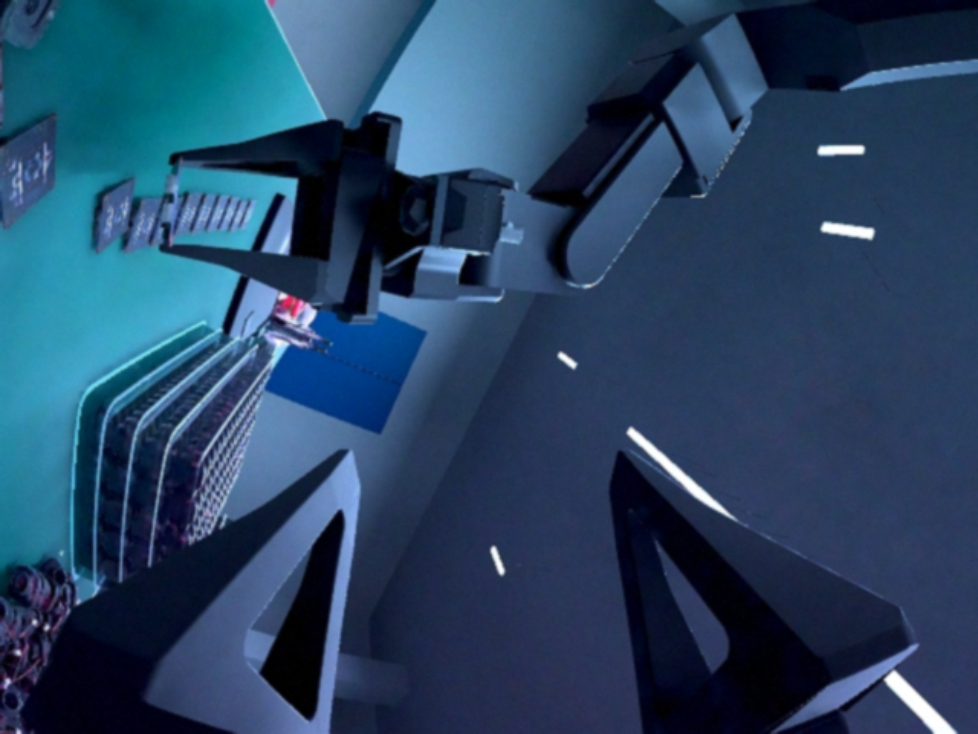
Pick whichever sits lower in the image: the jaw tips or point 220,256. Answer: the jaw tips
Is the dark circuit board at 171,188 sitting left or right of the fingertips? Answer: left
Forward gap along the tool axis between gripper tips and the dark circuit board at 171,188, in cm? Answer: 8.3
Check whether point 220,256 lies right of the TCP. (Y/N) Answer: N
